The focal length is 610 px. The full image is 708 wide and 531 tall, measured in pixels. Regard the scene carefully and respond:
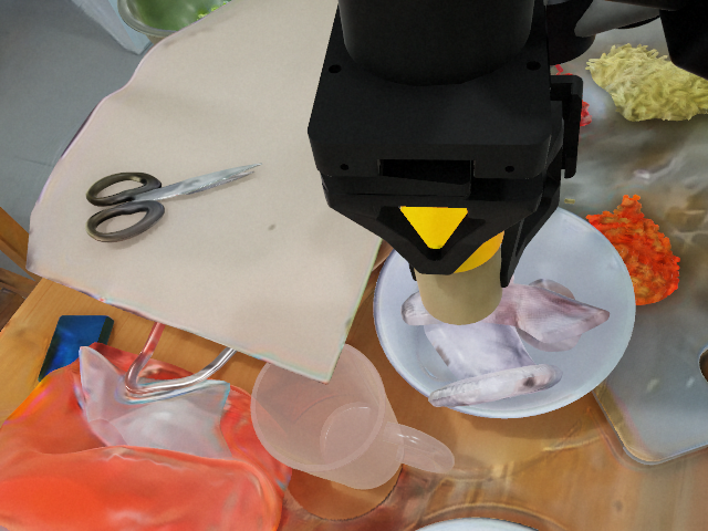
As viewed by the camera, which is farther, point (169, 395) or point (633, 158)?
point (633, 158)

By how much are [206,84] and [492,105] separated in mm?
382

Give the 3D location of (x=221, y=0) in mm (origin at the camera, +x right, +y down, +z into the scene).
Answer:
(-159, -319, 739)

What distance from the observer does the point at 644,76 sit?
521mm

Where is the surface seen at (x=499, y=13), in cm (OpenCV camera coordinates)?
(3.8, -6.5, 15.9)

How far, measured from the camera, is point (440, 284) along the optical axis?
0.27 metres

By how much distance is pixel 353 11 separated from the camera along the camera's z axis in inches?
6.55

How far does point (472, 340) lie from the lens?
1.306ft

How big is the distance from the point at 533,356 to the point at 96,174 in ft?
1.13

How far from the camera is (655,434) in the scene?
37.1 centimetres

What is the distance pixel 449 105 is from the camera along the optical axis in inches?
6.60

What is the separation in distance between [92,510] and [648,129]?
0.48 m

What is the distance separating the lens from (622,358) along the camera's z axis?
40.2cm

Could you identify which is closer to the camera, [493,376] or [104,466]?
[104,466]

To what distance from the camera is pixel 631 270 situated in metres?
0.42

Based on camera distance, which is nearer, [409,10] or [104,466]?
[409,10]

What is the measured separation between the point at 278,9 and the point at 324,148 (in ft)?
1.36
